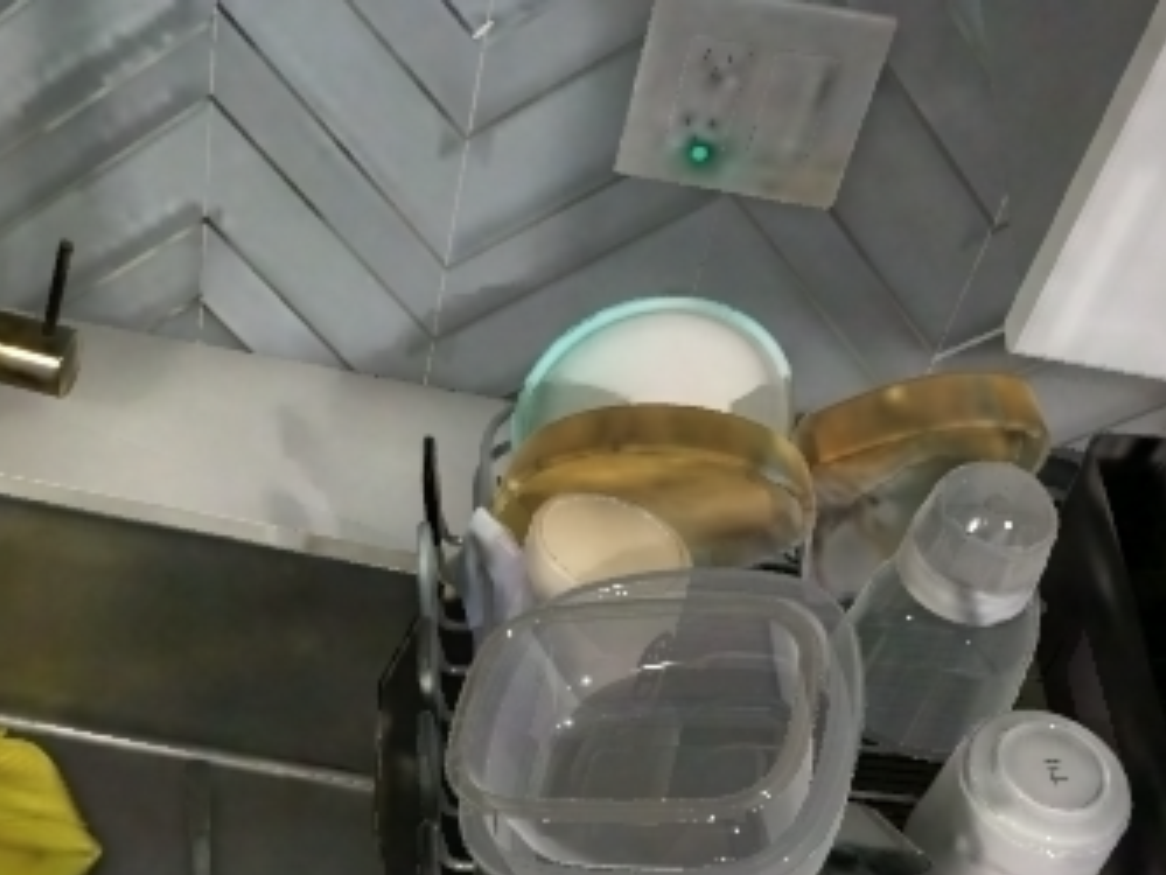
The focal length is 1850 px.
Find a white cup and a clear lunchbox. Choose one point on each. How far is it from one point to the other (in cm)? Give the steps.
White cup: at (1027, 873), depth ≈ 82.3 cm
Clear lunchbox: at (705, 684), depth ≈ 82.3 cm
Offset in the image plane ≈ 16.7 cm
Depth offset = 82.3 - 82.3 = 0.0 cm
Total distance = √(offset in the image plane² + depth offset²) = √(16.7² + 0.0²) = 16.7 cm
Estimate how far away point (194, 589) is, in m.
1.141
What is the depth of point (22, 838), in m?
1.197
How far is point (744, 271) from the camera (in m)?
1.077
